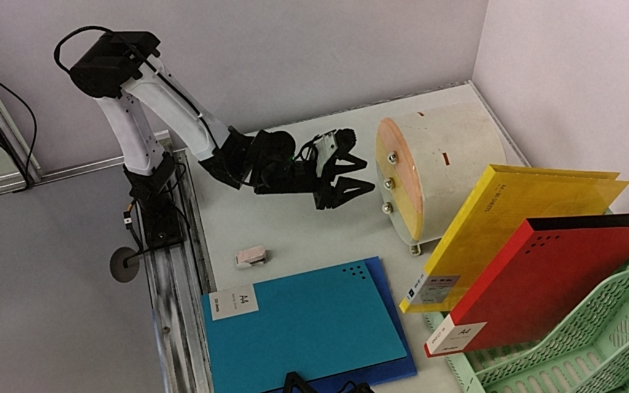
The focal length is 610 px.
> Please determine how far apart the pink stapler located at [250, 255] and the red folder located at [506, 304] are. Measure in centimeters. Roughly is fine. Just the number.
50
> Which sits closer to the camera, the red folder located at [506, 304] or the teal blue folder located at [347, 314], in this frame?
red folder
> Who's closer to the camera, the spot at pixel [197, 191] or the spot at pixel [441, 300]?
spot at pixel [441, 300]
